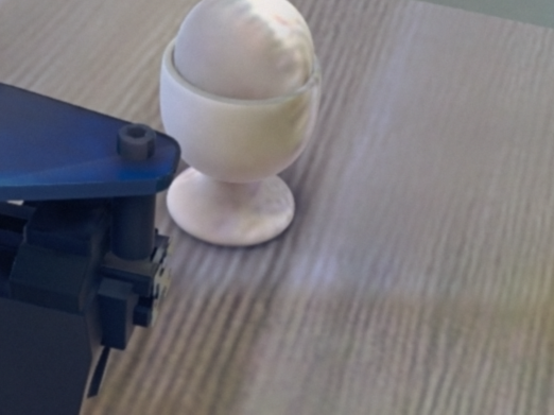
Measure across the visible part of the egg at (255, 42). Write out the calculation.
Physical span ~ 4.0 cm
Edge pixels: (176, 42), (313, 42)
Apparent span = 313 - 176 = 137 px
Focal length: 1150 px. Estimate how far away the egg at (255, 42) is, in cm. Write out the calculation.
Depth = focal length * physical span / apparent span = 1150 * 4.0 / 137 = 33.6 cm
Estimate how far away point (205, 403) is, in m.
0.315
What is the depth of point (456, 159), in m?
0.416
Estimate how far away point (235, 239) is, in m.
0.364
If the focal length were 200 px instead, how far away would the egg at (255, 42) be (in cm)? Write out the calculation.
Depth = focal length * physical span / apparent span = 200 * 4.0 / 137 = 5.8 cm
